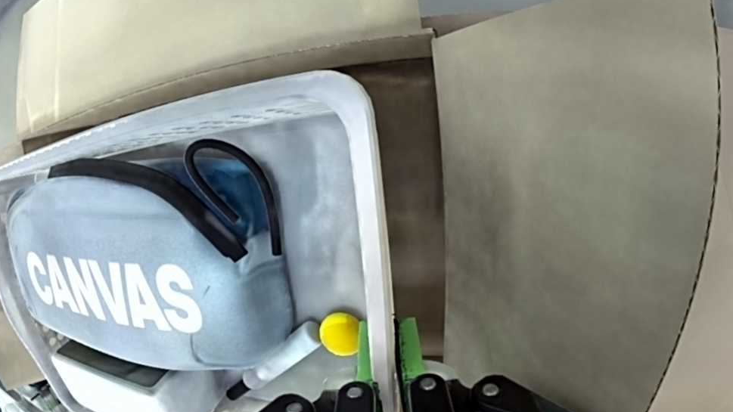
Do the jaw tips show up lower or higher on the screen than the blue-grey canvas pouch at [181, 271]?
Lower
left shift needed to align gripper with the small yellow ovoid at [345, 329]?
Yes
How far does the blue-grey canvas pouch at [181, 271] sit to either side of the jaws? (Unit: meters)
Left 0.095 meters
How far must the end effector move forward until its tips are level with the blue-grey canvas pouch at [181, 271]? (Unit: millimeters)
14 millimeters
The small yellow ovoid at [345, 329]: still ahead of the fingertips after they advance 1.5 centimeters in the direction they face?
Yes
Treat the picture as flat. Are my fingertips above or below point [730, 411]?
Above
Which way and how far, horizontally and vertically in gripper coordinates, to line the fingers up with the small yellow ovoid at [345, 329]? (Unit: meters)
Left 0.019 meters, down 0.015 meters
